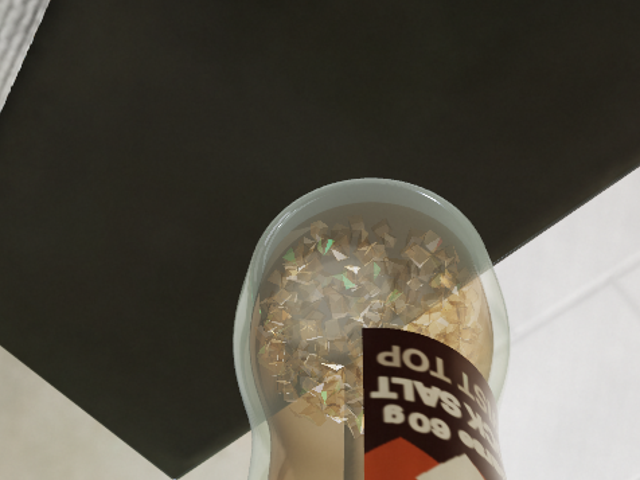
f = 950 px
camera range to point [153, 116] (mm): 219
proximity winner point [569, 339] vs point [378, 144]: point [378, 144]
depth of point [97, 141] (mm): 223
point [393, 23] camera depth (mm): 207
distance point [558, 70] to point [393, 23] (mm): 38
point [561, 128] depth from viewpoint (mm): 218
